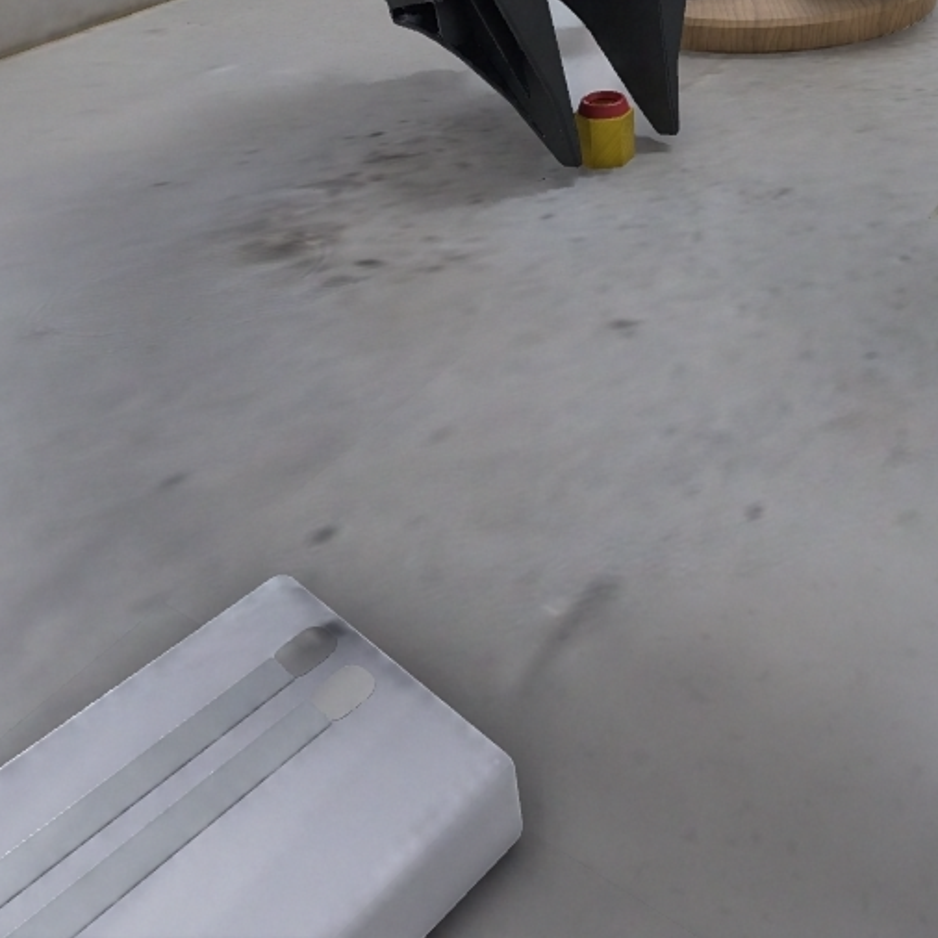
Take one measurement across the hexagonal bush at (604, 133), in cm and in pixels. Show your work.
True size: about 3.3 cm
Edges: (604, 90), (604, 168)
Size in pixels = 168 - 90 = 78 px
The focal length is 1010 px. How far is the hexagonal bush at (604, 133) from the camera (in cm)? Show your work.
Depth = focal length * true size / size in pixels = 1010 * 3.3 / 78 = 42.7 cm
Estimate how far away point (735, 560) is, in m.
0.23
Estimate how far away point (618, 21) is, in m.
0.43
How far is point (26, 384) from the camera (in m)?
0.32
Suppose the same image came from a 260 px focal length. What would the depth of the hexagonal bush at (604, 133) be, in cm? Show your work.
Depth = focal length * true size / size in pixels = 260 * 3.3 / 78 = 11.0 cm
